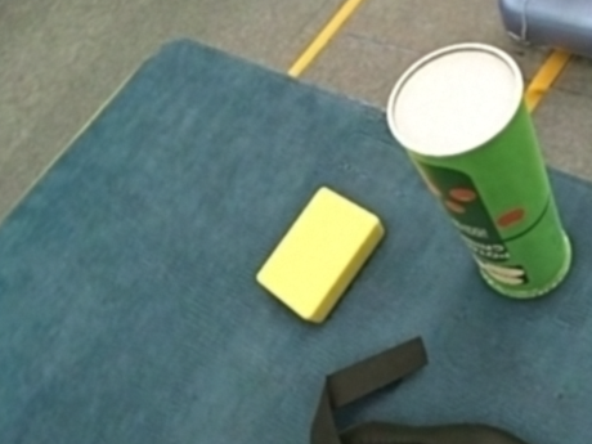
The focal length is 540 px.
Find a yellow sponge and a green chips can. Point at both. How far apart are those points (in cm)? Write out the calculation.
Yellow sponge: pixel (304, 274), depth ≈ 46.5 cm
Green chips can: pixel (447, 128), depth ≈ 26.2 cm
Gap across the image ≈ 14.4 cm
Depth gap = 46.5 − 26.2 = 20.3 cm
Distance = √(gap across the image² + depth gap²) = √(14.4² + 20.3²) = 24.9 cm
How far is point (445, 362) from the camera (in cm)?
40.6
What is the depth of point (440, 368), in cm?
40.5
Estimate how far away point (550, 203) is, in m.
0.336
